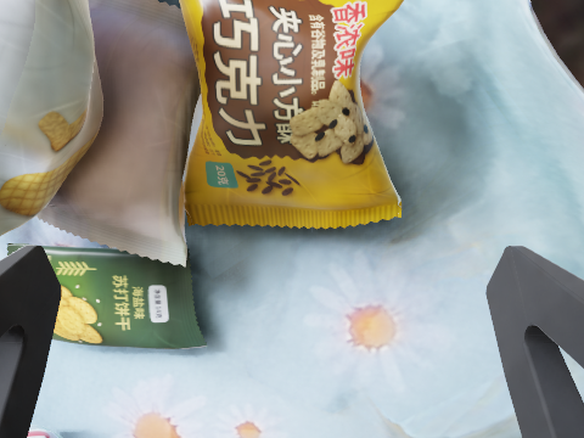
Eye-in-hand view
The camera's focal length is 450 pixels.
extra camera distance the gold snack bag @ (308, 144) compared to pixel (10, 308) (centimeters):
8
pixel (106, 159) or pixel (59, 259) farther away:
pixel (59, 259)
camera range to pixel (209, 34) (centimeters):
14
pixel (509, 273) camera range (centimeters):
9
